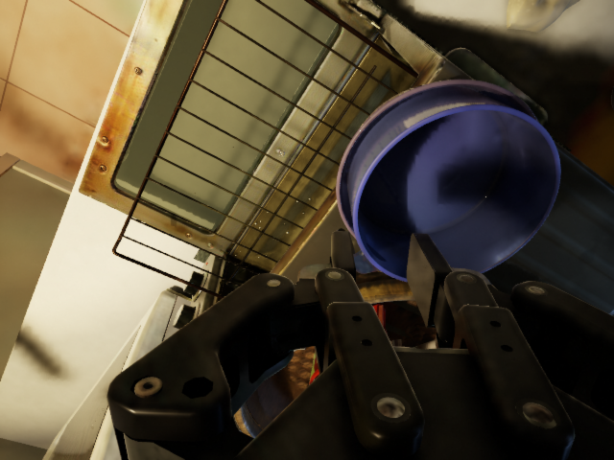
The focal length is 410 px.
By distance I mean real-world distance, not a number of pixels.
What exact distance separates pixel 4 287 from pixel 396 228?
1.293 meters

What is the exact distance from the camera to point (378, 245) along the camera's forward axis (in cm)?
25.0

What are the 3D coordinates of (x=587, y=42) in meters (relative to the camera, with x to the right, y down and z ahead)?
(0.322, -0.215, 0.471)

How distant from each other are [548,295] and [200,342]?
0.317 ft

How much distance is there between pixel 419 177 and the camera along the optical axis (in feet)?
0.831

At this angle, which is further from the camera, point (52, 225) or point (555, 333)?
point (52, 225)

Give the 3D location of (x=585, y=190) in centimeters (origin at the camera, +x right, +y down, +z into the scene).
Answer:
(19.5, -2.8, 28.7)

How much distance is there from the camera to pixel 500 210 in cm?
25.3

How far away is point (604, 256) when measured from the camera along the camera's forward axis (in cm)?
32.3

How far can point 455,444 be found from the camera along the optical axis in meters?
0.073

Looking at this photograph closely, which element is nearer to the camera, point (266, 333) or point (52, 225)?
point (266, 333)

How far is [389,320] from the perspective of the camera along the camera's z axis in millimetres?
358

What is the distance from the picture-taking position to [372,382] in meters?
0.077

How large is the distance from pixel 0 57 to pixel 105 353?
114.6cm

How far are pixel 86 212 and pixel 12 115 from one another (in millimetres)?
1171

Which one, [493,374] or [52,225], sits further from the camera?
[52,225]

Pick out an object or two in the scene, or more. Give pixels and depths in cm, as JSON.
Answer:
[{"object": "purple bowl", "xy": [513, 101], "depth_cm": 20.7}]

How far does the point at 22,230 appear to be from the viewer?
1332 millimetres
